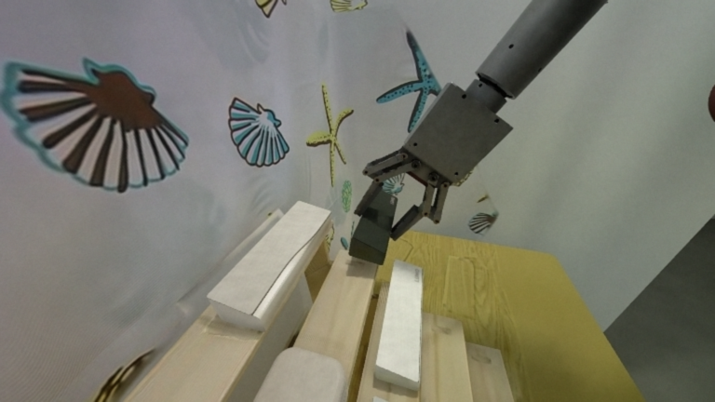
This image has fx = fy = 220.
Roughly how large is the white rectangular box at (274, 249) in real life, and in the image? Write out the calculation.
Physical span ≈ 15.8 cm
Endpoints: (230, 322), (304, 202)
Apparent span = √((304 - 230)² + (322 - 202)²) = 141 px
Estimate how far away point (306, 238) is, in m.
0.25
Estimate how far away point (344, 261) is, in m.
0.33
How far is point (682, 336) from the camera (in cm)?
106.9
